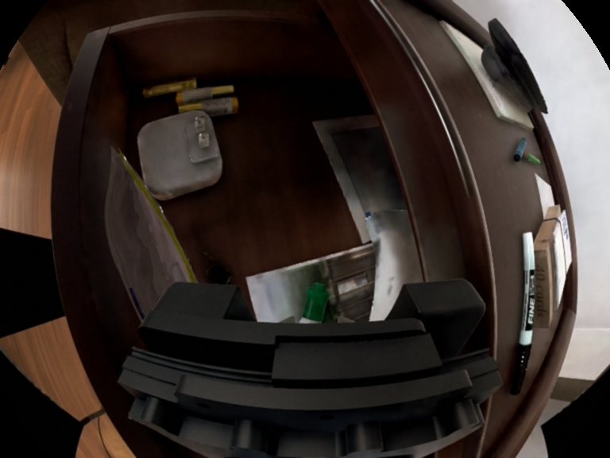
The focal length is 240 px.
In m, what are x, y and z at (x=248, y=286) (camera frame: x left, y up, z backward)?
(0.040, -0.041, -0.162)

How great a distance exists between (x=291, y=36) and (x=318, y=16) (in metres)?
0.029

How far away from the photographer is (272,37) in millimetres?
142

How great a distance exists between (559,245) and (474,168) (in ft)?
0.548

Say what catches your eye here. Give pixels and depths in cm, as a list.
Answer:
- battery (201, 93): 15.5 cm
- black remote control (503, 50): 11.4 cm
- white charger (189, 142): 14.0 cm

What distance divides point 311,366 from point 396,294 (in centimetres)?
16.4

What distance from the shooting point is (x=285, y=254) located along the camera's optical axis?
17.8 cm

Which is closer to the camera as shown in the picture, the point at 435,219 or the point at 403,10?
the point at 435,219

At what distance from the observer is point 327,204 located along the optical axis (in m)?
0.196

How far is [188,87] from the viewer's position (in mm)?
159

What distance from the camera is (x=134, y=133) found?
0.145 m

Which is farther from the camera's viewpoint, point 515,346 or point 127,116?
point 127,116

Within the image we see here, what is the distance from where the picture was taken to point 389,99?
90mm

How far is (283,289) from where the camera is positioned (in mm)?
170

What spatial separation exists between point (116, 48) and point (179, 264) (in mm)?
163

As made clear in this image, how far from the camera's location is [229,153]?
0.172 m

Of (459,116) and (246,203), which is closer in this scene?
(459,116)

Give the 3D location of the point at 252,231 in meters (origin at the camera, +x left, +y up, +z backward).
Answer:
(0.039, -0.002, -0.171)
